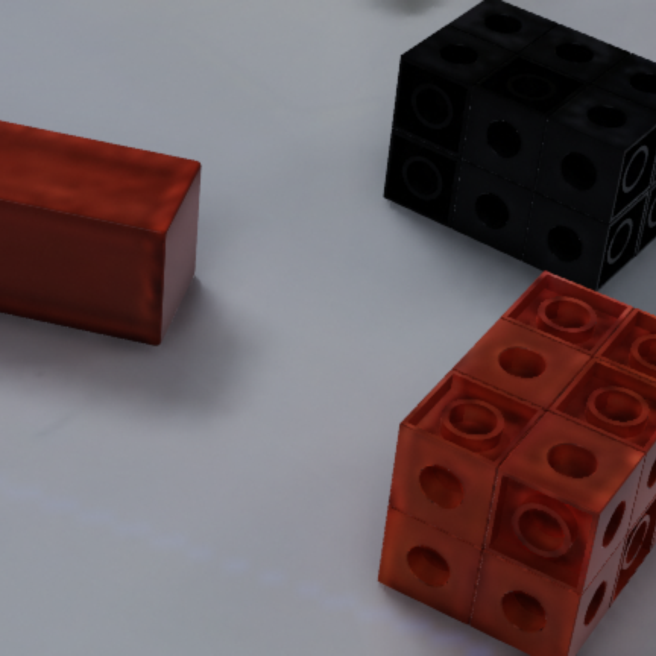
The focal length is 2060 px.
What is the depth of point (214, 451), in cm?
40.2
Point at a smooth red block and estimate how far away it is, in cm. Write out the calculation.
Location: (46, 211)
Edges: (18, 317), (57, 132)
Apparent size = √((57 - 18)² + (317 - 132)²) = 189 px
Real size ≈ 4.0 cm
Depth = focal length × real size / apparent size = 2060 × 4.0 / 189 = 43.6 cm
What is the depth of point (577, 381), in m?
0.369
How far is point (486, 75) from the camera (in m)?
0.453
